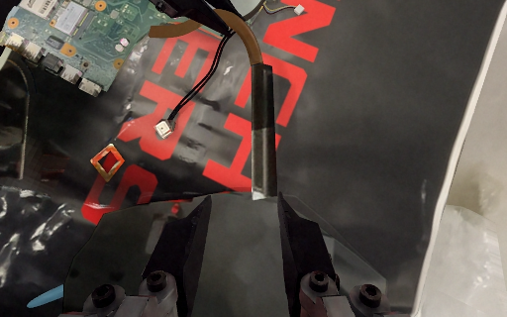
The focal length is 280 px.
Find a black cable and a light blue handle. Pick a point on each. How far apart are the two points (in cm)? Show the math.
Black cable: at (160, 126), depth ≈ 23.4 cm
Light blue handle: at (51, 294), depth ≈ 21.1 cm
Gap across the image ≈ 15.0 cm
Depth gap = 23.4 − 21.1 = 2.3 cm
Distance = √(gap across the image² + depth gap²) = √(15.0² + 2.3²) = 15.2 cm
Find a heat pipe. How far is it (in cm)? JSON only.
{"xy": [260, 151], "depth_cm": 16.6}
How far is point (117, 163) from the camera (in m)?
0.235
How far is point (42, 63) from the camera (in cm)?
24.3
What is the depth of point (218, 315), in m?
0.206
